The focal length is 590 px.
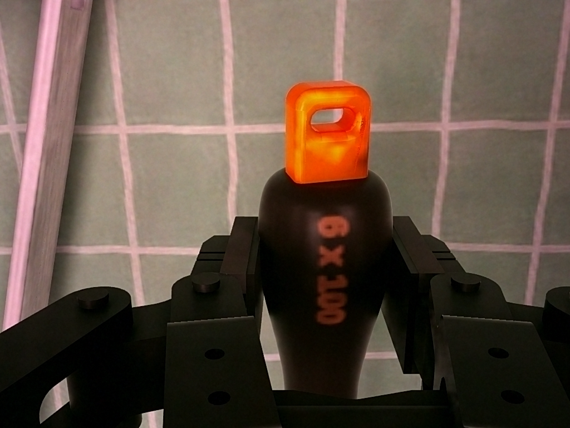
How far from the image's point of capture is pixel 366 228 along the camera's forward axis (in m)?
0.119

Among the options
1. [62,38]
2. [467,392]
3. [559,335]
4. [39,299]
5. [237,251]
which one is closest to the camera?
[467,392]

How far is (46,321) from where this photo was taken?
0.091 m

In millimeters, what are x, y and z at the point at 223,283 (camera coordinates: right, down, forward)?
(-11, 12, 104)

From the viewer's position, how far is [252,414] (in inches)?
2.44

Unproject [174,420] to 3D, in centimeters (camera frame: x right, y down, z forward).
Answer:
(-1.2, 2.1, 6.1)

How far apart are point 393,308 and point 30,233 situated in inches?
5.13

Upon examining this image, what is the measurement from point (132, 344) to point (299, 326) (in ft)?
0.141

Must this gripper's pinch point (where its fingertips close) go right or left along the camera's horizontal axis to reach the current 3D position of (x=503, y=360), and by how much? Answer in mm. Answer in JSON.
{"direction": "right", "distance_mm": 18}

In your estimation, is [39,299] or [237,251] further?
[39,299]

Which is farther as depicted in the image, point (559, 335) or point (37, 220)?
point (37, 220)

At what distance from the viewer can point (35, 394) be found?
79mm

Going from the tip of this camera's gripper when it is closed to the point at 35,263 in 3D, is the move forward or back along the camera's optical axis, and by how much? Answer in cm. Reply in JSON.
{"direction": "forward", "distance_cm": 6.7}

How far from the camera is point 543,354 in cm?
7.3

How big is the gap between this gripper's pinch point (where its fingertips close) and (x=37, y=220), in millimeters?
110

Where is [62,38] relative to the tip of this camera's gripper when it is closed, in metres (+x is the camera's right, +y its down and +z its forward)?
(-0.077, -0.066, 0.038)

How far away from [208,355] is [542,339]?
2.20 inches

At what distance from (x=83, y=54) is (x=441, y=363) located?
0.170 meters

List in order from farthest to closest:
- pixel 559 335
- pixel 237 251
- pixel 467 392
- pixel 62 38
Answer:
1. pixel 62 38
2. pixel 237 251
3. pixel 559 335
4. pixel 467 392

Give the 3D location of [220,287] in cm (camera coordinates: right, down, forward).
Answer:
(-1.1, 1.3, 10.2)

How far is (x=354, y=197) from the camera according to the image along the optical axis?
0.386 feet

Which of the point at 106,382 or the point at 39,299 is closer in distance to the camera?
the point at 106,382

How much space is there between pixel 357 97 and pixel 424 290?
4.0 cm

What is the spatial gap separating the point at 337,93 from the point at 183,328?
0.059 meters

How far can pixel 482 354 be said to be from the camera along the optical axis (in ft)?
0.239

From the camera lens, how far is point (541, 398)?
0.064 metres

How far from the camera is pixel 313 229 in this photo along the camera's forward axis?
0.117m
